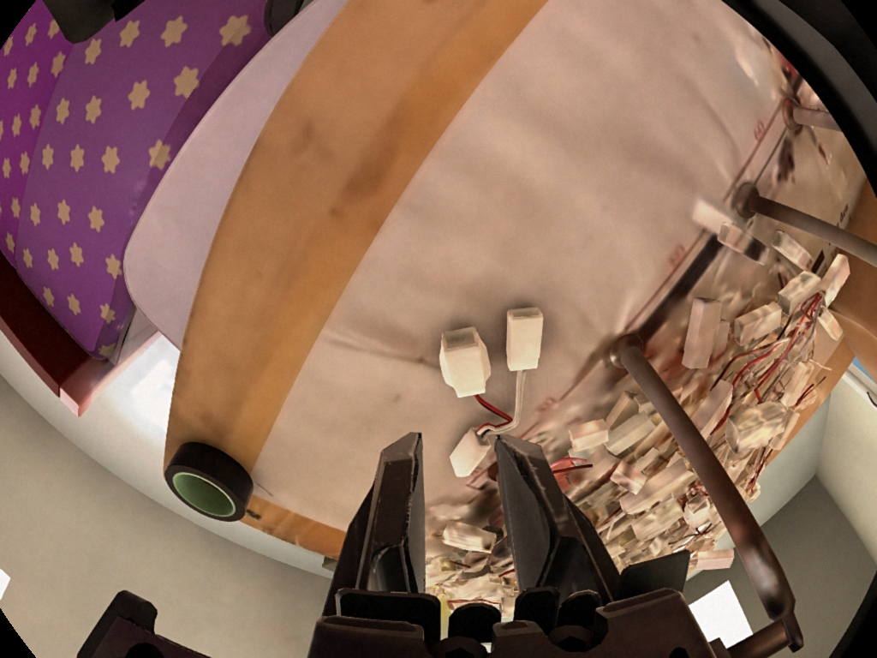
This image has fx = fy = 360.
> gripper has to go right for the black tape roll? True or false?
false
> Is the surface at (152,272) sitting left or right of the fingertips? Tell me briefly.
Left, no doubt.
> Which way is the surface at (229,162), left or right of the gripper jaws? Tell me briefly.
Confirmed: left.
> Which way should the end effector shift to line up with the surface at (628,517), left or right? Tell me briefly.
Right, no doubt.
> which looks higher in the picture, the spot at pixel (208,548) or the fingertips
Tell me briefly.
In the picture, the fingertips appear higher than the spot at pixel (208,548).
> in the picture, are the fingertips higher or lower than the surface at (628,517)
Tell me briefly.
In the picture, the fingertips appear higher than the surface at (628,517).
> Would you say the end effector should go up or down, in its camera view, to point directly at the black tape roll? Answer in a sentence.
It has to go down to point at the black tape roll.
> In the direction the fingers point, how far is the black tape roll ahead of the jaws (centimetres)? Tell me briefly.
That'd be 4.9 centimeters.
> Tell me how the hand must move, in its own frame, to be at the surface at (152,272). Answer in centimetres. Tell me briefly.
Move 14.6 centimeters left, 5.1 centimeters up and 4.8 centimeters forward.
